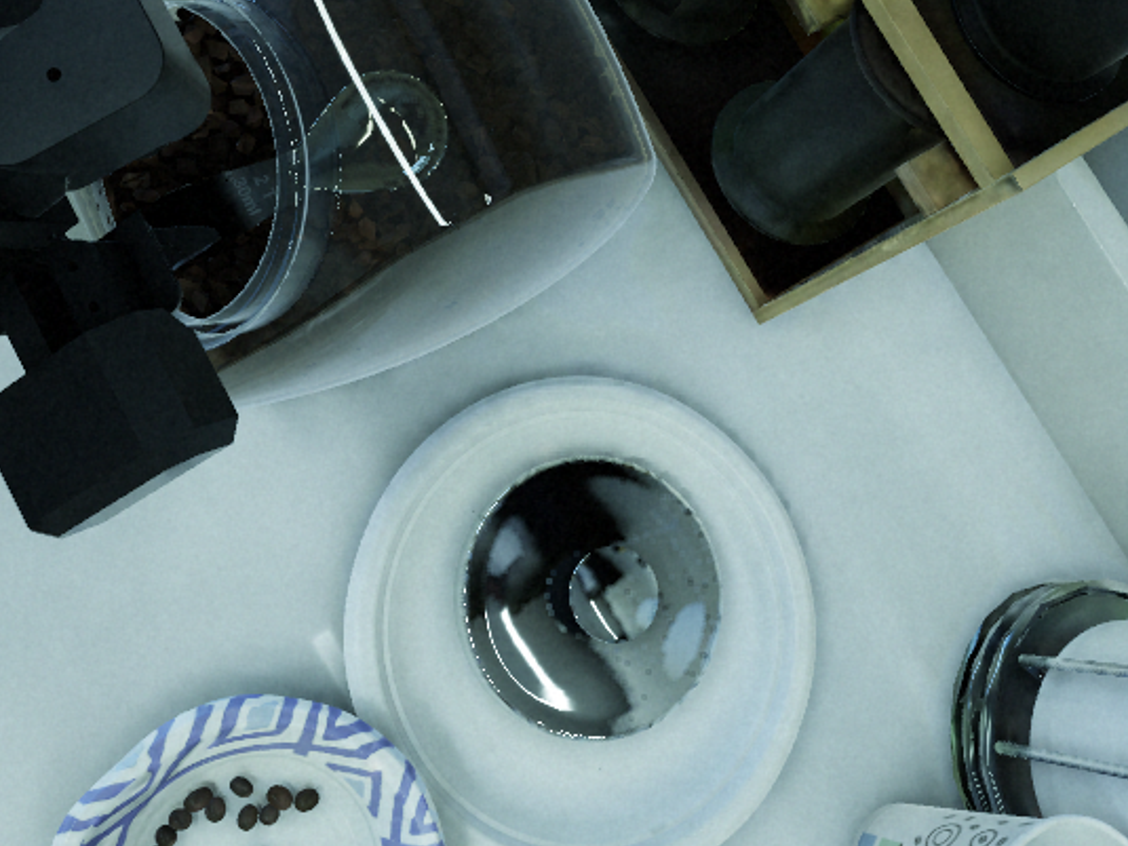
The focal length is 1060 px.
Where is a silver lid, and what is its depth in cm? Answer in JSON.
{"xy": [614, 612], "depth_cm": 46.2}
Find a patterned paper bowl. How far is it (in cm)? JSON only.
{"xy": [348, 819], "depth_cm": 44.8}
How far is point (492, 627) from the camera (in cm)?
47.0
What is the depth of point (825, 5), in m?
0.437
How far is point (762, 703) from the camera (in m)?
0.503
